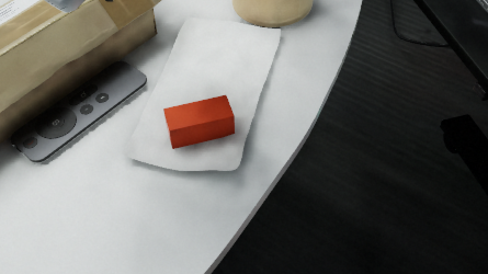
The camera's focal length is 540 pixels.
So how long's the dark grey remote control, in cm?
14.0 cm
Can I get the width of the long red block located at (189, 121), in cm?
3.7 cm
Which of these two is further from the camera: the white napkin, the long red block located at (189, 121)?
The white napkin
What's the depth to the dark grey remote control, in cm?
51.1 cm
